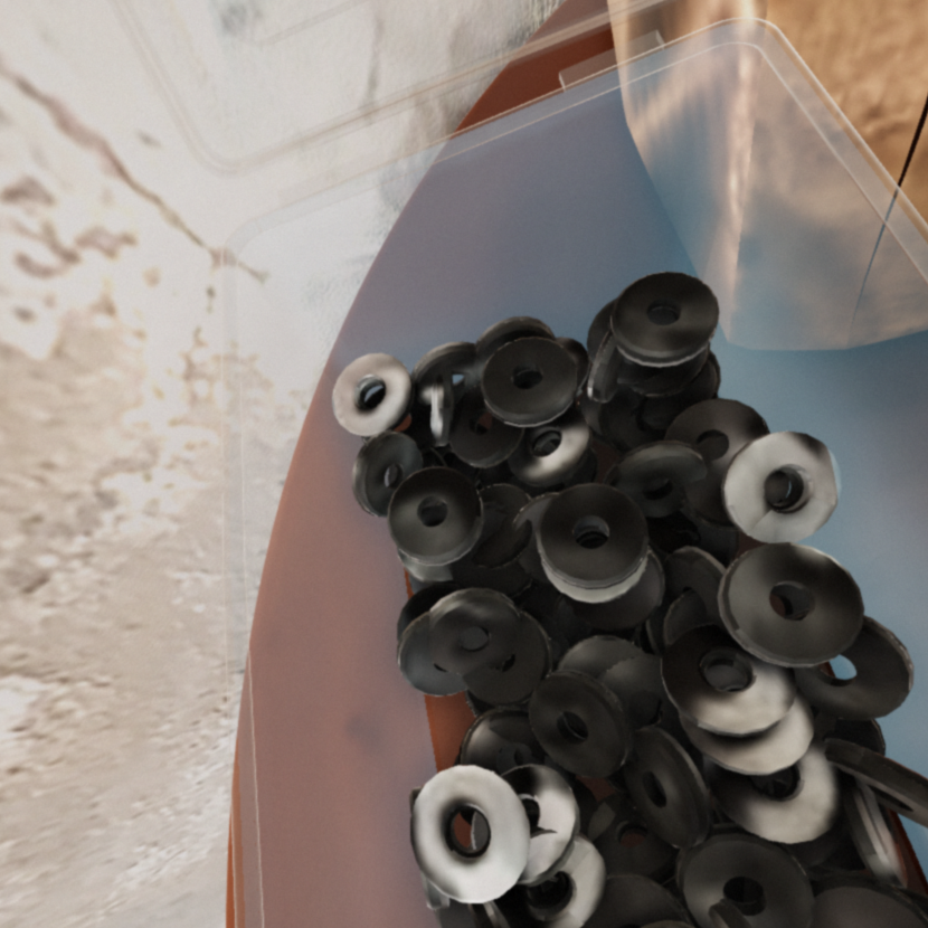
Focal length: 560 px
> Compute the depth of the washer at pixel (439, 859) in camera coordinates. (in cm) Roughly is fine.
About 7 centimetres.
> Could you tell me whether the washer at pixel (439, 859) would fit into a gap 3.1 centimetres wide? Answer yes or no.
Yes.
